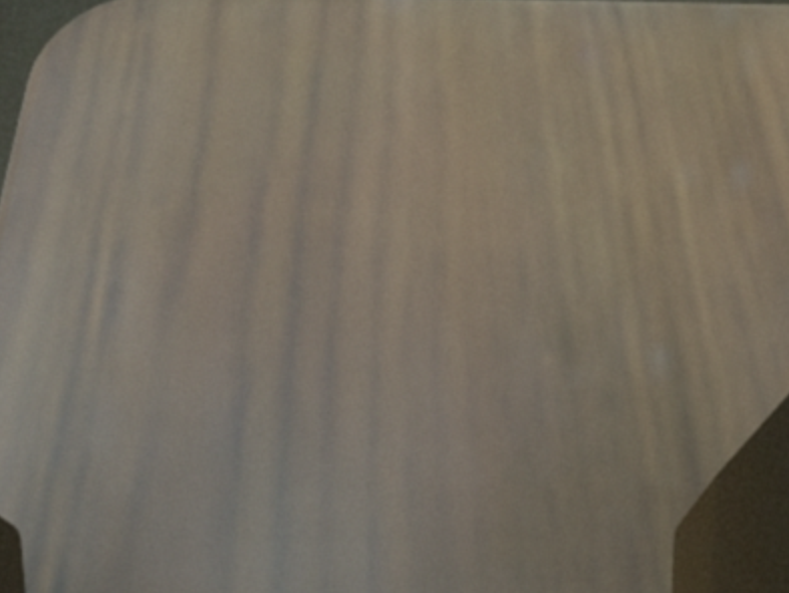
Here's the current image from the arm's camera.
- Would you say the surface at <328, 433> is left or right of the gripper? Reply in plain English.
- Looks like left.
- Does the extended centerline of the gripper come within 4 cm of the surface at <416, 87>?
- no
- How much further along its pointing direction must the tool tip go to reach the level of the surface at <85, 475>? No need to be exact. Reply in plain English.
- Approx. 7 cm.
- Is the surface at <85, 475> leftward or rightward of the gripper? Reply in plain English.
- Easy: left.
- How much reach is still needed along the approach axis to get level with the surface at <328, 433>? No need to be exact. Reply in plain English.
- About 7 cm.
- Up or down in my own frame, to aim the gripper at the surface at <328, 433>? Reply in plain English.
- Go down.
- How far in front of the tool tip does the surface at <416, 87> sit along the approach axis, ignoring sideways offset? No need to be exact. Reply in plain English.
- 13 cm more.
